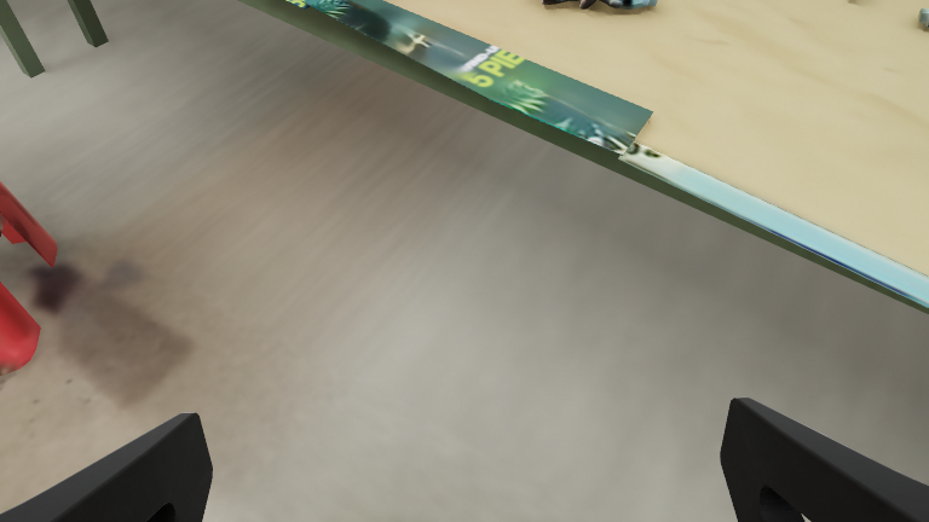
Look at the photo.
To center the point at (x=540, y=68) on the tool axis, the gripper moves 4.4 cm right and 1.0 cm up.
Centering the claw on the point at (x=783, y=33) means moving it 18.7 cm right and 2.2 cm up.
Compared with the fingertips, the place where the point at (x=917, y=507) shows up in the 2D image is lower.
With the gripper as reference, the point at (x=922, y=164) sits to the right.
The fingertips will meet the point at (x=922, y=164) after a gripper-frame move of 21.2 cm right, 2.0 cm down and 19.6 cm forward.
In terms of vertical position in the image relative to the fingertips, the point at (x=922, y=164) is further up.
